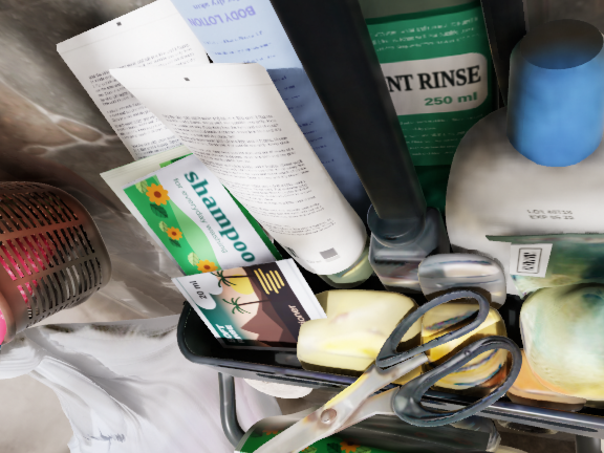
What's the depth of the surface at x=9, y=404 in this frame? [cm] A rough figure will do.
=> About 62cm.
How far away does the white tubes at pixel x=250, y=134 sit from the point where this was shot? [cm] A rough figure will do.
=> About 18cm.
From the camera's point of view, is the scissors at pixel x=335, y=422 or the brown sachet at pixel x=274, y=305 farther away?
=> The brown sachet.
From the camera, how far is the surface at x=594, y=305? [cm] A rough figure will do.
=> About 19cm.
Say how far the scissors at pixel x=335, y=422 is from the brown sachet at pixel x=274, y=305. [cm] A rough figure will do.
=> About 7cm.
What's the spatial distance between the white tubes at pixel x=250, y=134 and the surface at x=495, y=77? [cm] A rough figure will do.
=> About 11cm.
